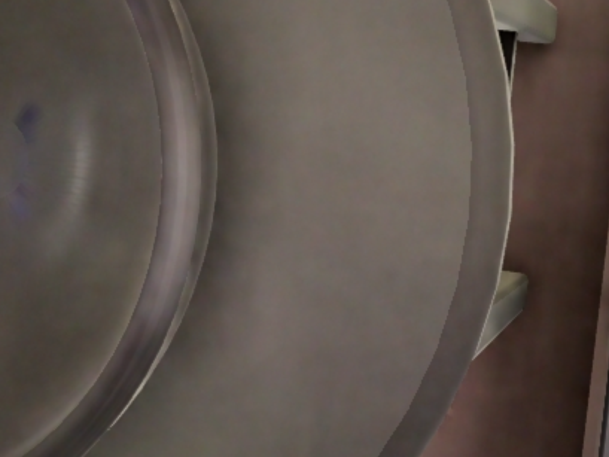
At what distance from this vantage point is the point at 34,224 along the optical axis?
25.0 cm

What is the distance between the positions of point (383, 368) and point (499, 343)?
583mm

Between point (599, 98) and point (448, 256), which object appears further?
point (599, 98)

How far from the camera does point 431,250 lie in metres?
0.23

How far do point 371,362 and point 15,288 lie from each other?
0.274ft

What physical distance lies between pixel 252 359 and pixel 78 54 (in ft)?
0.26

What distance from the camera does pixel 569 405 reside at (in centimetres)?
79.5

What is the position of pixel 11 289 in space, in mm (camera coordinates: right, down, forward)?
(-67, 14, 250)

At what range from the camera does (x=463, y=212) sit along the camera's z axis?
23.1 centimetres

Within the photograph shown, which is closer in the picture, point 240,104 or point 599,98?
point 240,104

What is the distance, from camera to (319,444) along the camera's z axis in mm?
244

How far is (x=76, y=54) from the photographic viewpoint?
24.1 centimetres

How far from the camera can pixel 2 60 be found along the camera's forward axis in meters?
0.25

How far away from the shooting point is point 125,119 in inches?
9.32

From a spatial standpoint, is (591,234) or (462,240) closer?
(462,240)

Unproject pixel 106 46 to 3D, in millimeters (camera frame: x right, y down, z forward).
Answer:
(-43, -40, 234)

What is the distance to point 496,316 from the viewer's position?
2.009 ft

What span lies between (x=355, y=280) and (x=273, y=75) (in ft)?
0.16

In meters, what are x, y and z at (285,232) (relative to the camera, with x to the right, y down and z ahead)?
(-0.004, 0.001, 0.242)

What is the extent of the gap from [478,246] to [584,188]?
0.57 meters

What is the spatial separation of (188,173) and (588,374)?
662 mm
